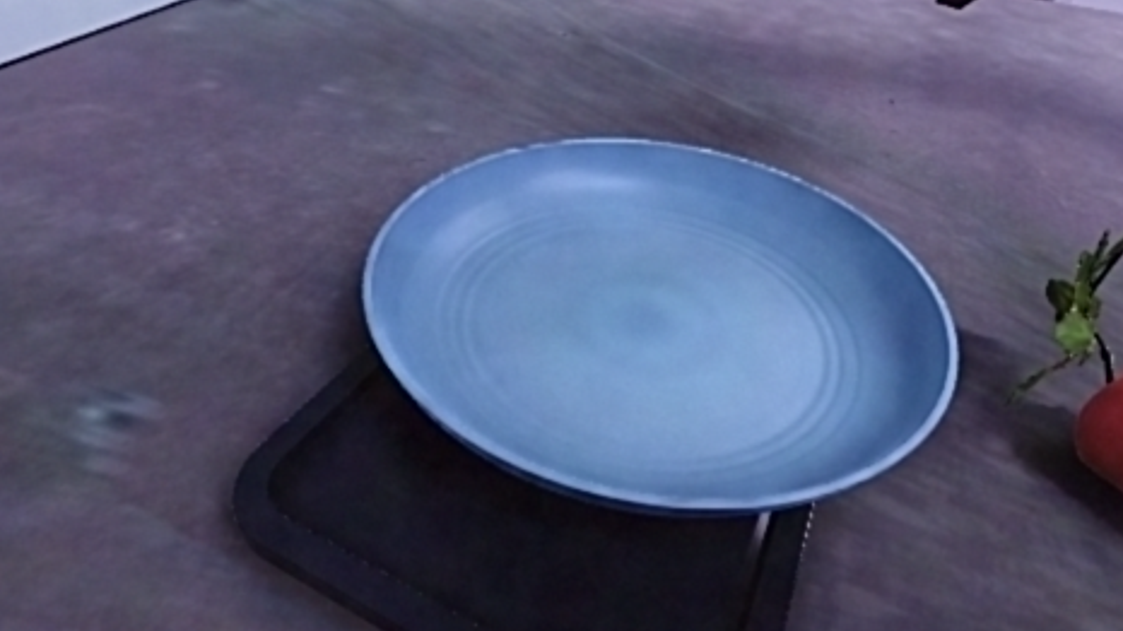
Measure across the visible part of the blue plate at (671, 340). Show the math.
Actual span ≈ 19.6 cm
Edges: (368, 328), (954, 328)
Apparent span = 954 − 368 = 586 px
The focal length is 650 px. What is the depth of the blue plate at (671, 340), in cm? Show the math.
Distance from the camera = focal length × actual span ÷ apparent span = 650 × 19.6 ÷ 586 = 21.7 cm
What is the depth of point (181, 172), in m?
0.324
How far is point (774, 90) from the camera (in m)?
0.447
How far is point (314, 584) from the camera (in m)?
0.174
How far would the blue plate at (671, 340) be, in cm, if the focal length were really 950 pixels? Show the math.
Distance from the camera = focal length × actual span ÷ apparent span = 950 × 19.6 ÷ 586 = 31.8 cm
